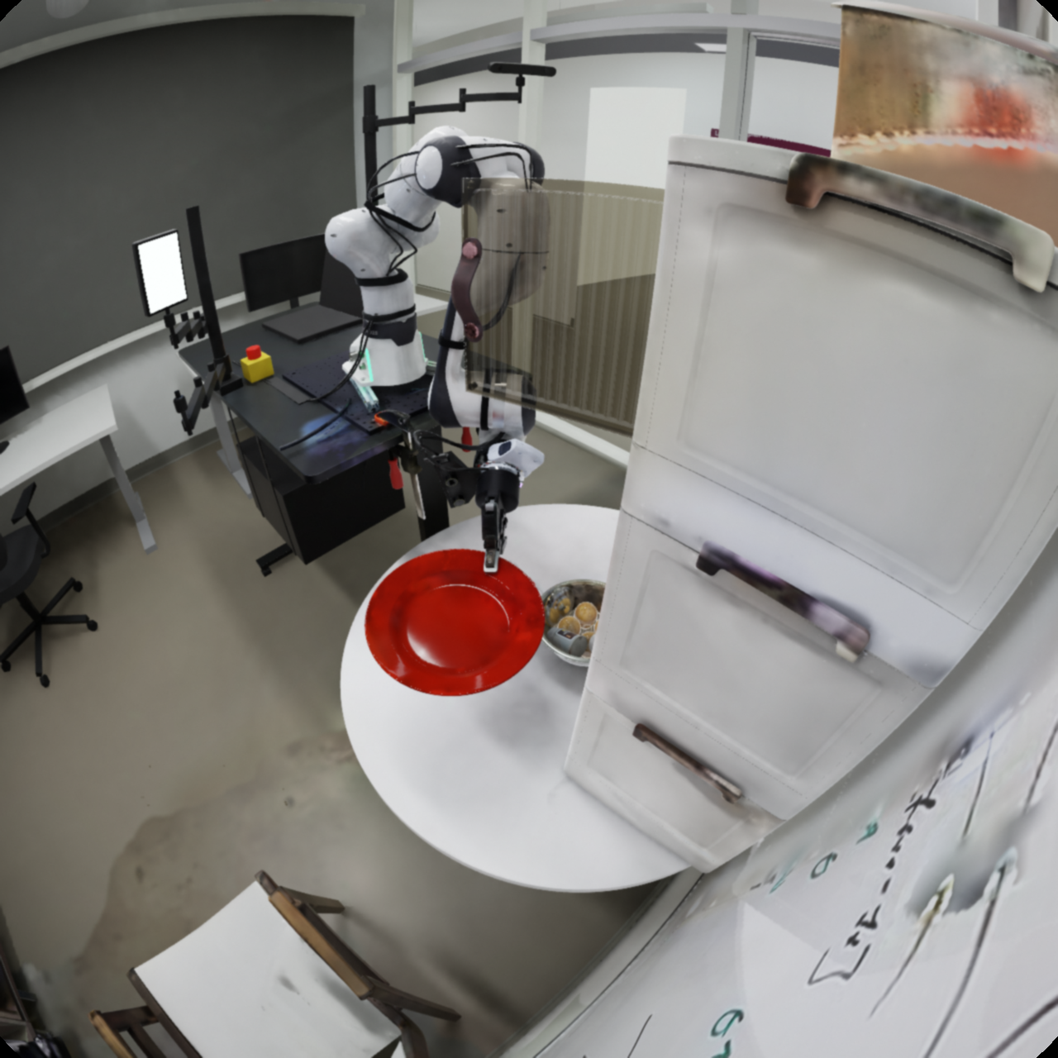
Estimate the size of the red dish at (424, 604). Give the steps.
True size: about 26.0 cm
Edges: (364, 622), (545, 622)
Size in pixels = 545 - 364 = 181 px
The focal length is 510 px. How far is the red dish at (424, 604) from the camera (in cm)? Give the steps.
Distance = focal length * true size / size in pixels = 510 * 26.0 / 181 = 73.3 cm
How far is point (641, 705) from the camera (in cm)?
51.8
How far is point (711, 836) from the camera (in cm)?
55.3
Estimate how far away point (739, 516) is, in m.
0.332
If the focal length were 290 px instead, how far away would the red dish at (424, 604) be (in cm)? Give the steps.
Distance = focal length * true size / size in pixels = 290 * 26.0 / 181 = 41.7 cm
